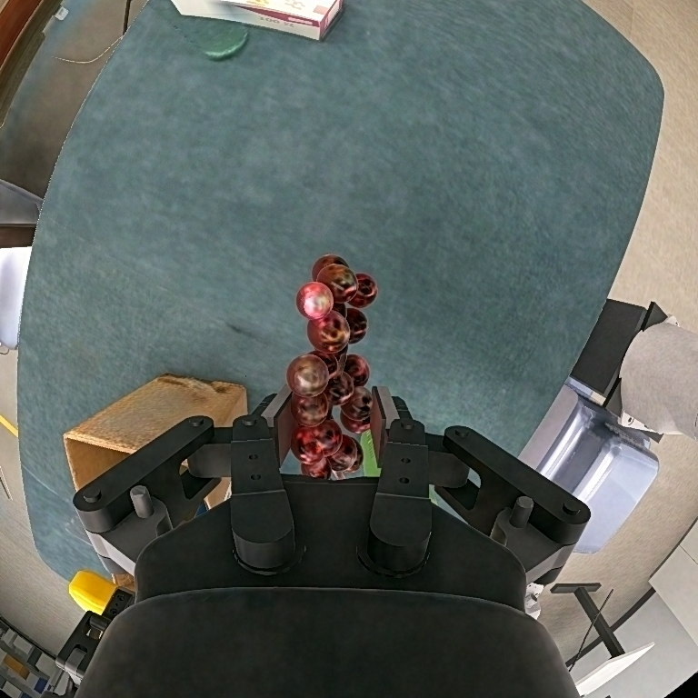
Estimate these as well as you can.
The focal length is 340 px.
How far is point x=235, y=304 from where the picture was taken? 337 millimeters.
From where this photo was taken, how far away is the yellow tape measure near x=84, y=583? 183 millimeters.
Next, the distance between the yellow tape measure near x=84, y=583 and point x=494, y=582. 327 millimeters.
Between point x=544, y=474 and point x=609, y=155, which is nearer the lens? Point x=609, y=155.
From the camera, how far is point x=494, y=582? 52 millimeters.
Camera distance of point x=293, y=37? 260 millimeters.
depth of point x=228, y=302 336 millimeters.
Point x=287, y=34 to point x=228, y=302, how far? 311 millimeters.
